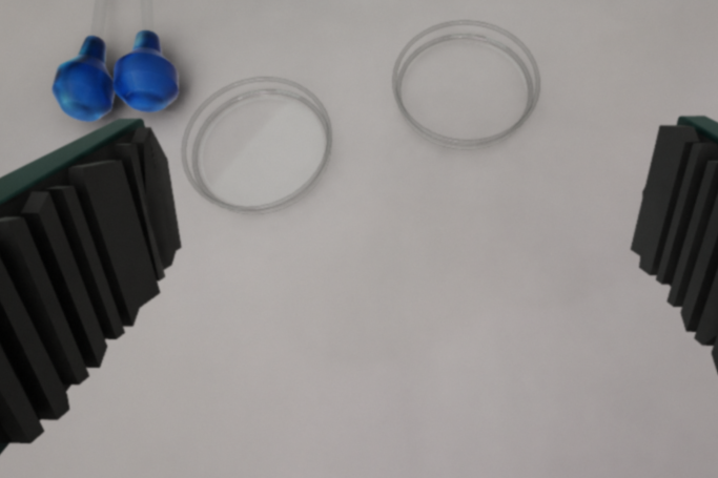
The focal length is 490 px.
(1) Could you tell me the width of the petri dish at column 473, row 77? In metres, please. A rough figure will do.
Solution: It measures about 0.09 m.
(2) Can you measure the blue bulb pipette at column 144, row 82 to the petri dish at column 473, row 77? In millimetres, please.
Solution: Straight line: 193 mm.
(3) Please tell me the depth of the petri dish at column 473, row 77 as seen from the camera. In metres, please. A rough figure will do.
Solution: About 0.30 m from the camera.
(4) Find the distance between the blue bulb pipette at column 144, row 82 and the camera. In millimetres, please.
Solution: Looks like 278 mm.
